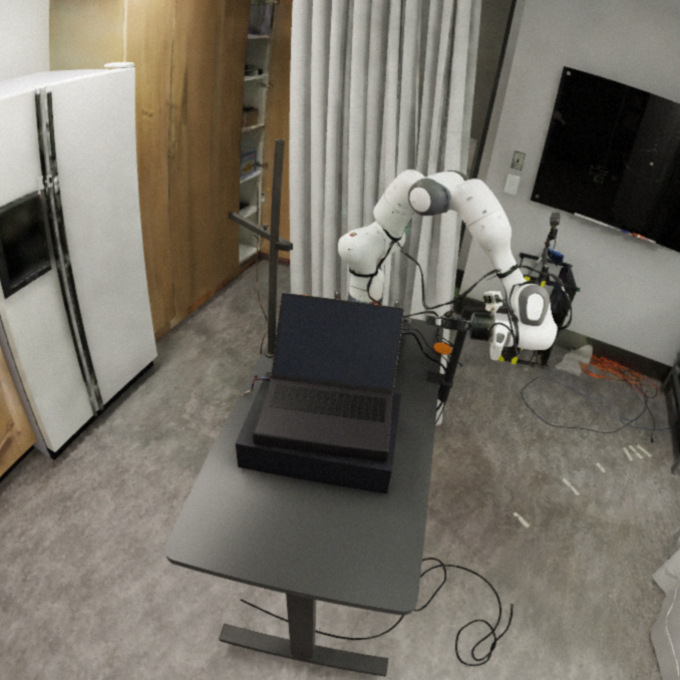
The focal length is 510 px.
| width across the laptop at <317, 340> | 1.1 feet |
| the laptop at <317, 340> depth (from camera) | 4.5 feet |
| sensor-to-pantry door at <184, 171> distance | 8.3 feet |
